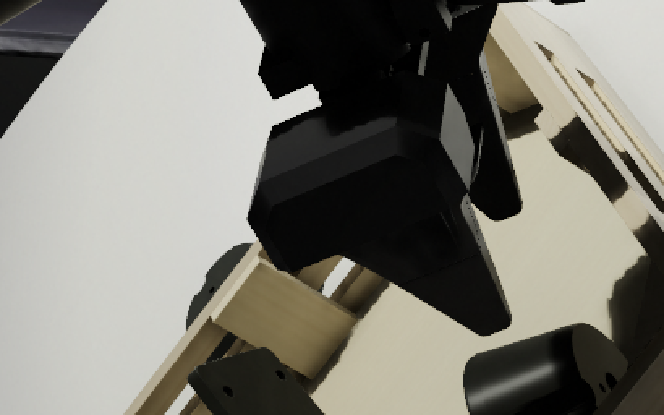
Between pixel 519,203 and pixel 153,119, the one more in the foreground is pixel 519,203.
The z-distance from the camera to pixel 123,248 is 1478mm.
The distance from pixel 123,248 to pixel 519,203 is 462mm.
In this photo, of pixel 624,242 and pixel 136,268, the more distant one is pixel 136,268.
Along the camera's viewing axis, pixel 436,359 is 1187mm out.
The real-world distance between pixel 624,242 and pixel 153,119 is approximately 450mm.
